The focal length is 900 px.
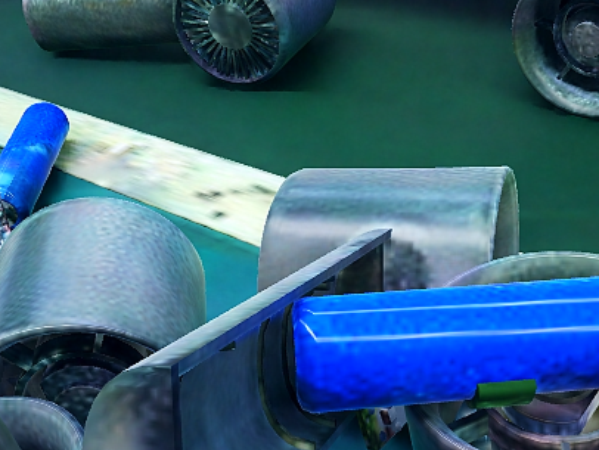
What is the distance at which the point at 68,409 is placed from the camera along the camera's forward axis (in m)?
0.193

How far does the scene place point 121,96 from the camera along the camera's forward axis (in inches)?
15.46

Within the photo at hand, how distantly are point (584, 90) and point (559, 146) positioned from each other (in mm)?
30

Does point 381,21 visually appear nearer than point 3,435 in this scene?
No

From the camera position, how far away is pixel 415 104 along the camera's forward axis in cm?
34.4

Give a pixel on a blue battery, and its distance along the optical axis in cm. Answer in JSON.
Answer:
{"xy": [379, 365], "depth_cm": 12.9}

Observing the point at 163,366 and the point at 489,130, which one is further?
the point at 489,130

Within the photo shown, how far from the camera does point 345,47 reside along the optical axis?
0.397 metres

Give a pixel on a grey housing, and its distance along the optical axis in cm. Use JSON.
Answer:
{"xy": [235, 21], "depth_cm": 36.2}

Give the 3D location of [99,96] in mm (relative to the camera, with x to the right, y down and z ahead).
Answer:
(-86, -55, 396)

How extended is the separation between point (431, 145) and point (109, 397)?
23.1 centimetres

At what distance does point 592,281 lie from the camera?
0.136 m

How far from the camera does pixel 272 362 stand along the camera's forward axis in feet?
0.503

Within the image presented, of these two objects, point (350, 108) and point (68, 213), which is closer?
point (68, 213)

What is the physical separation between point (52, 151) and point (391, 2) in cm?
18.5

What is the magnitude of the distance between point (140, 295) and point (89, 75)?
0.819 feet

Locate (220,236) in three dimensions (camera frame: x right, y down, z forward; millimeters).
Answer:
(-25, 4, 288)

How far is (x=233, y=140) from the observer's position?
0.343m

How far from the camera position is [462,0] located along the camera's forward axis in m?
0.420
